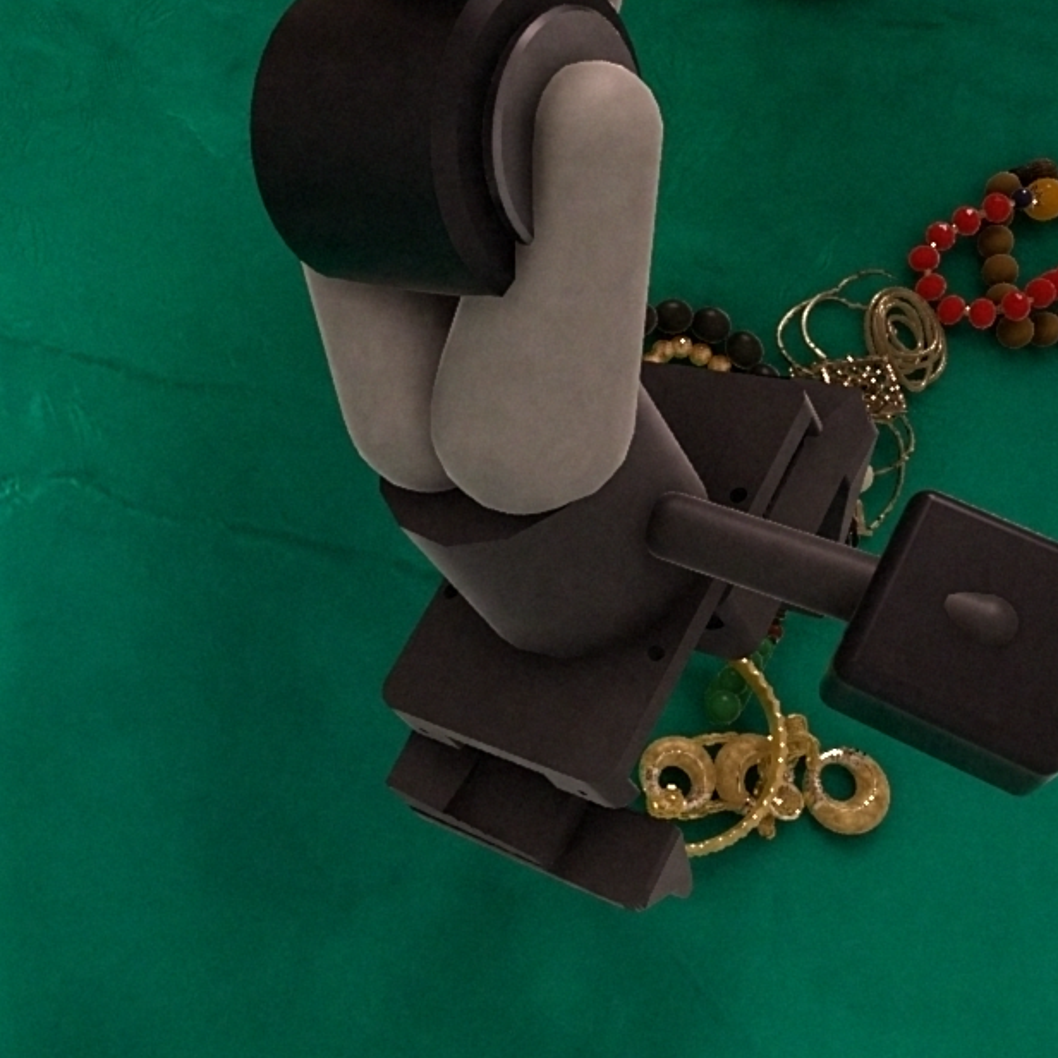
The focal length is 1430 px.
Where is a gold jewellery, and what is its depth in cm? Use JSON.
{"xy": [725, 768], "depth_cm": 42.7}
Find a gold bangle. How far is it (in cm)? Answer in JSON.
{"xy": [768, 794], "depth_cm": 41.8}
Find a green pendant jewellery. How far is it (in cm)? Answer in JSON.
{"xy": [720, 693], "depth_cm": 43.5}
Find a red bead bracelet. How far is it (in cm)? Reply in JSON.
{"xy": [1041, 193], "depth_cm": 51.0}
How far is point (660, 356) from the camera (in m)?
0.470
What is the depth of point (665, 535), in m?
0.281
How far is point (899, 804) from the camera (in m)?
0.443
